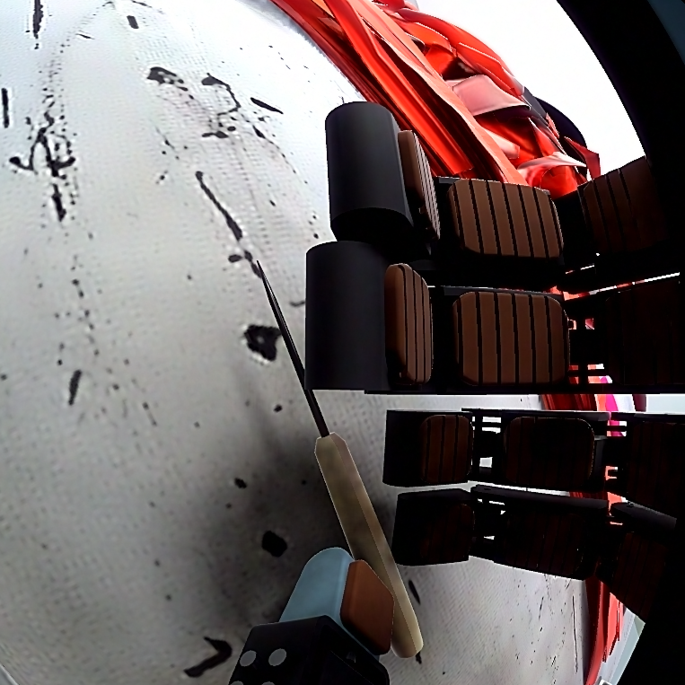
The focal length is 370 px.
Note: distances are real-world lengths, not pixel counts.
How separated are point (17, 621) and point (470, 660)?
0.19 m

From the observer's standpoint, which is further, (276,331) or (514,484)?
(276,331)

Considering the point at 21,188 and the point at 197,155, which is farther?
the point at 197,155

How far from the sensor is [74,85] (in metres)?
0.09

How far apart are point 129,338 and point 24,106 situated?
101mm

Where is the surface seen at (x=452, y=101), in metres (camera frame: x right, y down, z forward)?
(0.076, -0.159, 0.201)

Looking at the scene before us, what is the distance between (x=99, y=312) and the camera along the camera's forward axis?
8.1 cm

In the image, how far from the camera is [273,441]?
10.1cm

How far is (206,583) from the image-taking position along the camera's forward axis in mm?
77

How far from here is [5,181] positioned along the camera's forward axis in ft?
0.23

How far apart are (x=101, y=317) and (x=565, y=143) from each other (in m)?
0.45

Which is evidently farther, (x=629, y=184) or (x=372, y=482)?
(x=372, y=482)

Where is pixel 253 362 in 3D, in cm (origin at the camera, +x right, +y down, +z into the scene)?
(-2.6, 0.6, 10.5)

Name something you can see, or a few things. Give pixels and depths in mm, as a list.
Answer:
- awl [352, 488]: 86 mm
- red strip [394, 83]: 191 mm

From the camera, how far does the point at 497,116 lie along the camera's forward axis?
0.27m

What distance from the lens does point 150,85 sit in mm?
109

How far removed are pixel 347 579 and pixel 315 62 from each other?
9.93 inches

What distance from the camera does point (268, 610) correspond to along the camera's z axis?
3.31 inches
